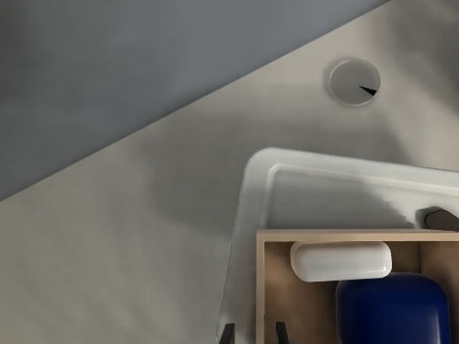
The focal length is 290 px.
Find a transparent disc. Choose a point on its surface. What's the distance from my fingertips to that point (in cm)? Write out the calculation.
Where the fingertips would meet: pixel (255, 339), depth ~ 18.1 cm
Transparent disc: pixel (353, 74), depth ~ 42.7 cm
Ahead = object depth - fingertip depth = 42.7 - 18.1 = 24.6 cm
Right of the fingertips ~ 14.1 cm
Down from the fingertips ~ -26.2 cm
Distance = sqrt(ahead**2 + right**2 + down**2) = sqrt(24.6**2 + 14.1**2 + (-26.2)**2) = 38.6 cm
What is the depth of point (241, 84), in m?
0.44
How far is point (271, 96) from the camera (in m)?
0.43
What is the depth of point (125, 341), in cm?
39.4
